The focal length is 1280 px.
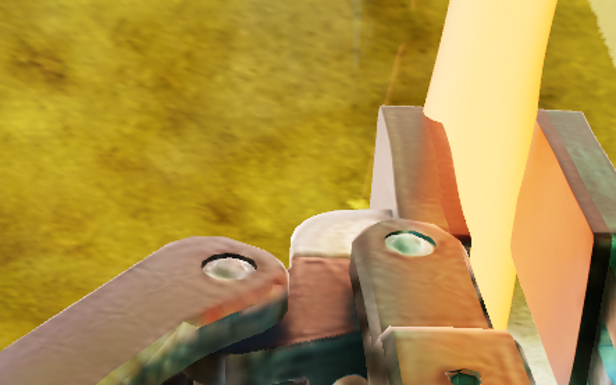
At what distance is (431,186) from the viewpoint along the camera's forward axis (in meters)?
0.147

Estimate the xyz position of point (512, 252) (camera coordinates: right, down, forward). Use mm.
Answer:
(28, 8, 177)

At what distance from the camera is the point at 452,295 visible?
11.9cm

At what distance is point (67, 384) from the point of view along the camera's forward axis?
4.05 inches

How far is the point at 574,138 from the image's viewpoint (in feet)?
0.527

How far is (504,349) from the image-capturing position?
0.340 ft

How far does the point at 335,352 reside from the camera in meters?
0.124

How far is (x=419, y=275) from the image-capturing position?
122 millimetres

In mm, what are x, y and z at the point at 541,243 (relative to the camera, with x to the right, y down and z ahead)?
(29, 6, 160)

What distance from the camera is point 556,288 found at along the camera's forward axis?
0.152 m

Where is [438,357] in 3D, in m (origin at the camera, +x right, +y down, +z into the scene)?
(0.010, 0.013, 0.102)

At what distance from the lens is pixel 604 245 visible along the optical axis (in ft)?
0.450
